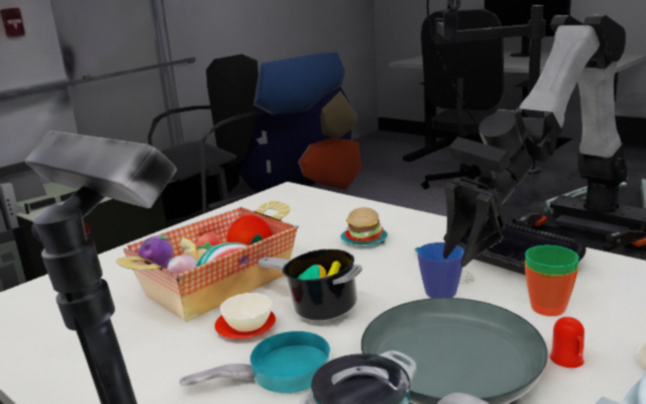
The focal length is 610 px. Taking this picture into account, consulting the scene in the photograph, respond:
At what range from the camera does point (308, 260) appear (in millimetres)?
1041

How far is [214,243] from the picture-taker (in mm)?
1134

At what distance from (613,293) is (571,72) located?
0.38 metres

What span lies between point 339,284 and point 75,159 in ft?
1.83

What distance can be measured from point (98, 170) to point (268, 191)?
1203 mm

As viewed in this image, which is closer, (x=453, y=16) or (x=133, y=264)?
(x=133, y=264)

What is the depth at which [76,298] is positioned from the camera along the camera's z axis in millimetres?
462

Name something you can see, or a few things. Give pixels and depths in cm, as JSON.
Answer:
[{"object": "cream bowl", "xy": [235, 307], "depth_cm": 99.6}, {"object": "toy hamburger", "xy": [362, 224], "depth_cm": 123.1}, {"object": "teal pot", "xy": [410, 371], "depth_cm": 71.0}, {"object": "black pot", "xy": [325, 305], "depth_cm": 95.0}, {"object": "teal frying pan", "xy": [280, 372], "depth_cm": 85.5}, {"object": "green cup", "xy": [567, 259], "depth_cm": 95.9}]

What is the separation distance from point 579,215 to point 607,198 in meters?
0.07

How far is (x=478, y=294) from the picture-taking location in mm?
1030

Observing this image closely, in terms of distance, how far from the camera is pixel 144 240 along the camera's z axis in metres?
1.05

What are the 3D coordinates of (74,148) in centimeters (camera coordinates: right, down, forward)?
(-19.2, -4.1, 46.7)

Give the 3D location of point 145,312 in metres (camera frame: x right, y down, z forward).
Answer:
(-0.306, 0.191, 1.048)

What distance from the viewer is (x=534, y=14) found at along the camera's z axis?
1565mm

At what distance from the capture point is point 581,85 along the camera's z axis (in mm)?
1163

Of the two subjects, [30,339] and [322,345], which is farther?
[30,339]

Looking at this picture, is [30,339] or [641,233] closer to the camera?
[30,339]

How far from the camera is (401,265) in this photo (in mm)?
1156
